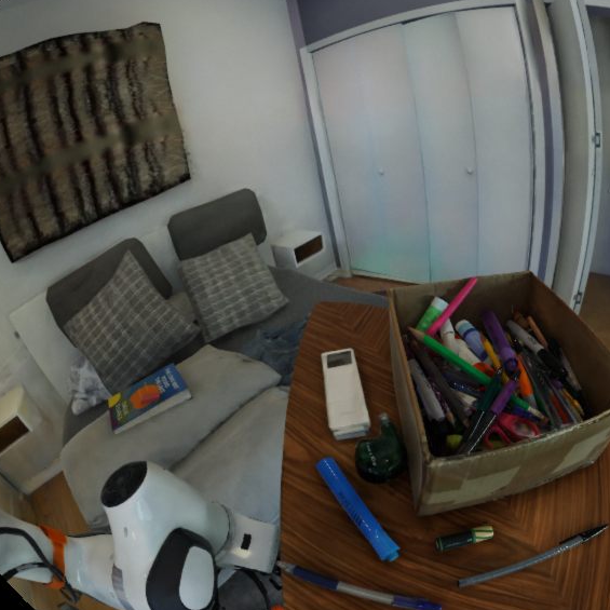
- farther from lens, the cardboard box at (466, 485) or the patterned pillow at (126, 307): The patterned pillow
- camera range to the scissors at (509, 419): 218 millimetres
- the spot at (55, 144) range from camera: 1083 millimetres
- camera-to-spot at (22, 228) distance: 1084 millimetres
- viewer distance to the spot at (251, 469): 594 millimetres
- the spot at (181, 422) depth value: 684 millimetres
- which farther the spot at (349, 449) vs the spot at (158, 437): The spot at (158, 437)
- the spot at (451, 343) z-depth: 319 millimetres
